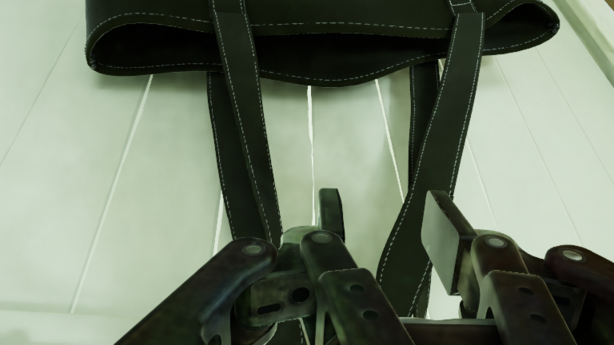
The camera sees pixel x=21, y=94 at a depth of 385 millimetres.
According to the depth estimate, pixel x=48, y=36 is 438 millimetres from the camera.
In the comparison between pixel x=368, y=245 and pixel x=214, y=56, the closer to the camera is pixel x=368, y=245.
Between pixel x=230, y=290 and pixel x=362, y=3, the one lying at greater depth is pixel x=362, y=3.
